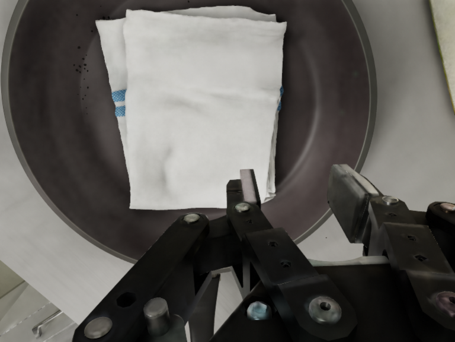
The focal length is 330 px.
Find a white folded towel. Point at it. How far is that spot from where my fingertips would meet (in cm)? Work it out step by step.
Where the fingertips would meet: at (289, 184), depth ~ 16.7 cm
White folded towel: at (177, 144), depth ~ 32.3 cm
Forward = object depth - fingertip depth = 32.3 - 16.7 = 15.6 cm
Right of the fingertips ~ -8.0 cm
Down from the fingertips ~ -3.3 cm
Straight-line distance = sqrt(forward**2 + right**2 + down**2) = sqrt(15.6**2 + (-8.0)**2 + (-3.3)**2) = 17.8 cm
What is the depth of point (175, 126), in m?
0.313
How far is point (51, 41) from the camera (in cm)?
28.9
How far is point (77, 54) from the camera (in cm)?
30.9
